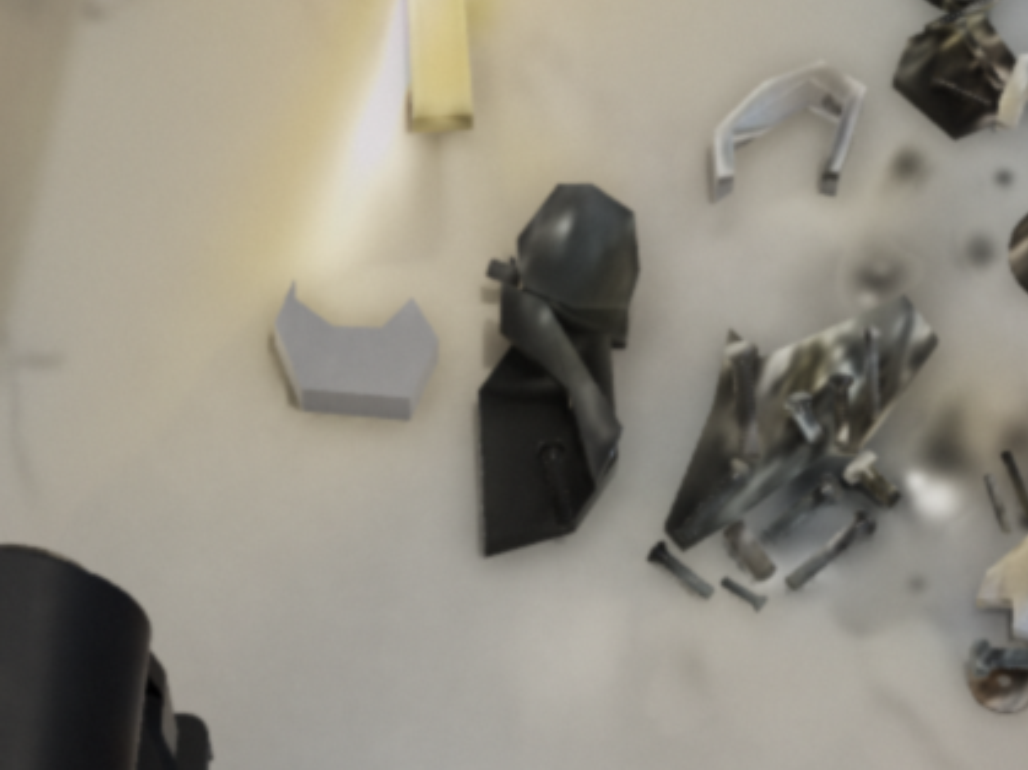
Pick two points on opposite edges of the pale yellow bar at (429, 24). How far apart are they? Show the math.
Physical span ~ 1.8 cm
Opposite edges: (407, 26), (465, 23)
Span in the image = sqrt((465 - 407)**2 + (26 - 23)**2) = 58 px
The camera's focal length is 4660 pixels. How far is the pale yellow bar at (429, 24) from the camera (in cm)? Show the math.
Distance = focal length * physical span / span in the image = 4660 * 1.8 / 58 = 144.6 cm
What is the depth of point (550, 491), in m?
1.324
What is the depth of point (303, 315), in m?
1.353
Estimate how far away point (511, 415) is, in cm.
134.1
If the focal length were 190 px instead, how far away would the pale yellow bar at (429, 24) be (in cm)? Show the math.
Distance = focal length * physical span / span in the image = 190 * 1.8 / 58 = 5.9 cm
